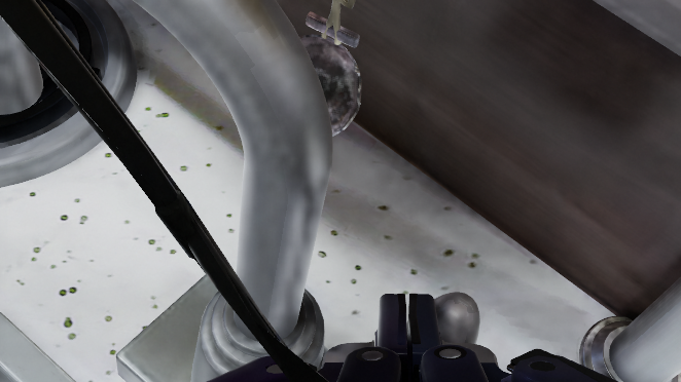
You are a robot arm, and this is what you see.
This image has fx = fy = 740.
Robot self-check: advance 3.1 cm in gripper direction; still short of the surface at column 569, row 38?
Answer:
Yes
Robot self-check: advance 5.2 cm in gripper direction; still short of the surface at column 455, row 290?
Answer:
Yes
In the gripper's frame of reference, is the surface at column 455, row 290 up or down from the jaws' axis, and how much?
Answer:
It's 3.1 cm down.
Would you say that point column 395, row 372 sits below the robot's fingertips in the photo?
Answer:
Yes.
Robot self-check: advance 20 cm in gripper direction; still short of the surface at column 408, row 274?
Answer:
No
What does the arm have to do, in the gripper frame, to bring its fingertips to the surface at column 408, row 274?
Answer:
It's 0.3 cm right, 2.4 cm down and 12.0 cm forward.
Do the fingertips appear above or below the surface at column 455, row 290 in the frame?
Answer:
The fingertips appear below the surface at column 455, row 290 in the frame.
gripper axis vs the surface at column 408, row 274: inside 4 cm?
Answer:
Yes
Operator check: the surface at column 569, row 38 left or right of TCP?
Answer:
That's right.
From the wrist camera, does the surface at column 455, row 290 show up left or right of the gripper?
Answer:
That's right.
